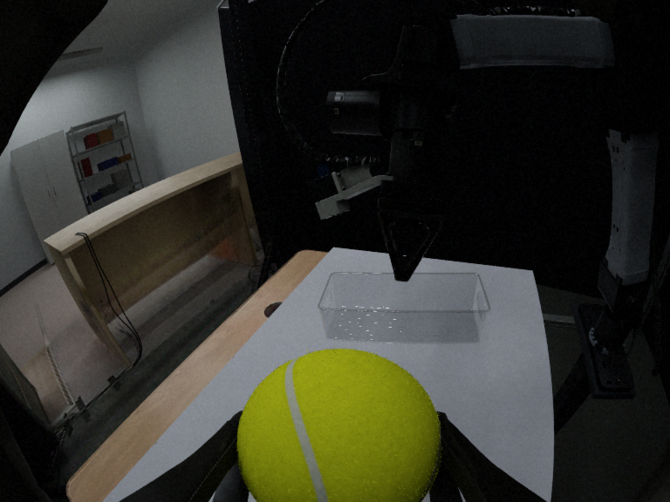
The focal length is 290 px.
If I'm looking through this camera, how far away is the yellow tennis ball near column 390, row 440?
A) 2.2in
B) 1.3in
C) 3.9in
A
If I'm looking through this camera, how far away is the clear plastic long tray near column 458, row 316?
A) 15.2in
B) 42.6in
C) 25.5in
A
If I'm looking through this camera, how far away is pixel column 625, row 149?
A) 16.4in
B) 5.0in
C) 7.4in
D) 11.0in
C
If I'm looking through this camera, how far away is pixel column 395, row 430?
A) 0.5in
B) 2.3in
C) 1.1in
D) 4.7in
B
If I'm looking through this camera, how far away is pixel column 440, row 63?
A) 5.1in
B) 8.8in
B
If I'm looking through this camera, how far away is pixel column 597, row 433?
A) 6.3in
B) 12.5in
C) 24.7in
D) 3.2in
C
